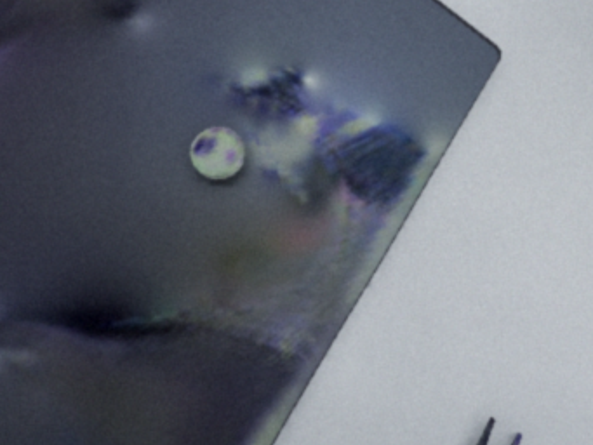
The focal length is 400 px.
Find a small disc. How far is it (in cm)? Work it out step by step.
Location: (225, 152)
Edges: (191, 152), (244, 152)
Size in the image = 244 − 191 = 53 px
True size ≈ 2.0 cm
Distance = focal length × true size ÷ size in the image = 400 × 2.0 ÷ 53 = 15.1 cm
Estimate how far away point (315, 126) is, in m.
0.160
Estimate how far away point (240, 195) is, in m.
0.153
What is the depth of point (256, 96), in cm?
16.3
